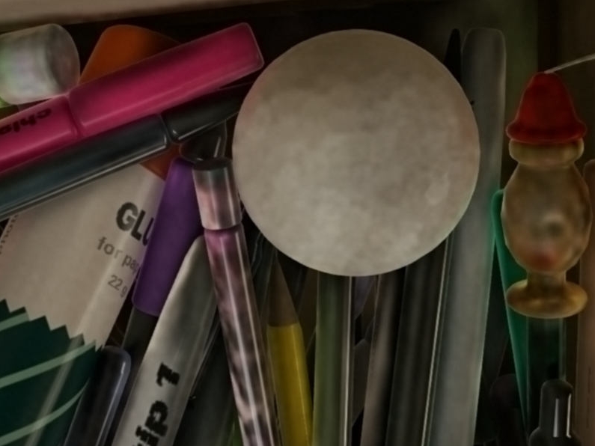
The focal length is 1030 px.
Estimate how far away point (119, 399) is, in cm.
19.5
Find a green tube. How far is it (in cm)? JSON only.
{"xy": [25, 72], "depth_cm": 18.2}
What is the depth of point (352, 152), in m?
0.158
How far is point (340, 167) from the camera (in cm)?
15.8
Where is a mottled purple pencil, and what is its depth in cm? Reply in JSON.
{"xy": [245, 382], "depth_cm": 19.0}
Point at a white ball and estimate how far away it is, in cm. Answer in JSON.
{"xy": [331, 166], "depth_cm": 15.8}
